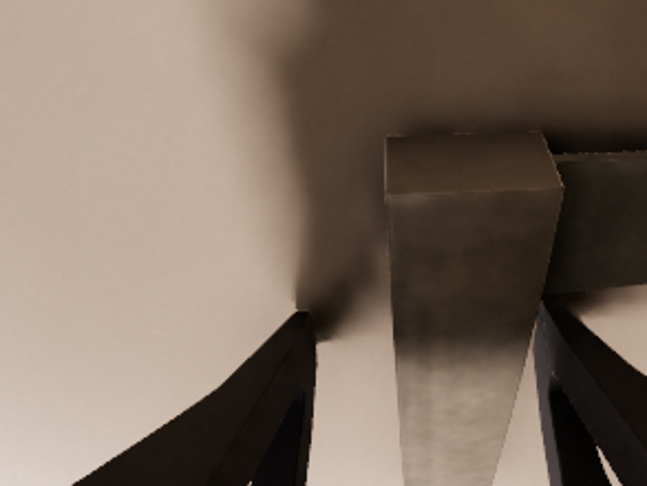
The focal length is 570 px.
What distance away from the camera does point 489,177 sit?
0.073 meters

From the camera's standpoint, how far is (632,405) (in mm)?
64

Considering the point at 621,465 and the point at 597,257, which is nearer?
the point at 621,465

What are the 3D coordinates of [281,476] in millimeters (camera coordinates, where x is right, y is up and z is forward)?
(-9, -43, 100)

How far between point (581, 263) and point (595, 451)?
3.5cm

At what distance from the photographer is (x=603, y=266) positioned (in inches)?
3.47

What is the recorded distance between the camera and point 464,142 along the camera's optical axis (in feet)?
0.258

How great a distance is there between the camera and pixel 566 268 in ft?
0.291

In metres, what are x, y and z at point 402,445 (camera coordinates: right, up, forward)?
(0.016, -0.046, 0.124)

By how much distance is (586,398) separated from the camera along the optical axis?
76 mm

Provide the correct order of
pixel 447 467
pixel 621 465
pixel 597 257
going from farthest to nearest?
pixel 447 467 > pixel 597 257 > pixel 621 465

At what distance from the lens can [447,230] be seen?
7.6 centimetres

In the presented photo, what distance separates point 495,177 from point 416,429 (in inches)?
2.63

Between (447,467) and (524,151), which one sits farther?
(447,467)

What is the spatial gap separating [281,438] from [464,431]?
0.134 ft

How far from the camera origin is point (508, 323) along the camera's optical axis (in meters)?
0.090

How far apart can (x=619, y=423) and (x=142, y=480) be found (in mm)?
58

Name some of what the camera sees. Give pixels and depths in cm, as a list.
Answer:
- grey try square [462,224]: 7.5 cm
